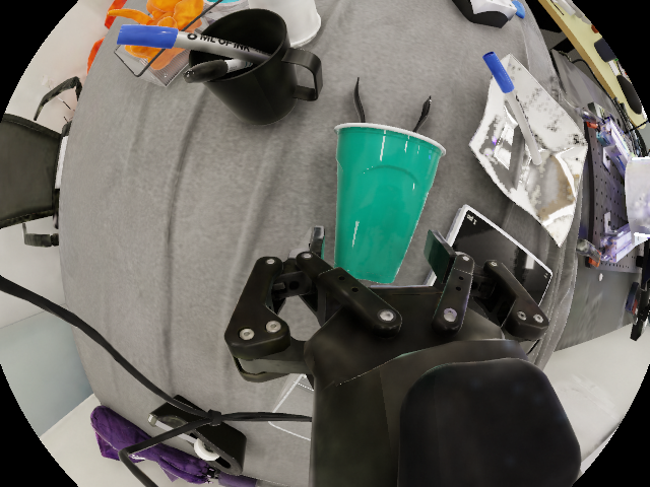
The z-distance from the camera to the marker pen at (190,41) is 4.5 inches.
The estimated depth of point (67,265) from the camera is 10.3 inches.
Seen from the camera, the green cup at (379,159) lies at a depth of 6.1 inches.
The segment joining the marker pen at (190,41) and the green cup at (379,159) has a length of 6.9 inches.
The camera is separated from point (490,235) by 8.8 inches.
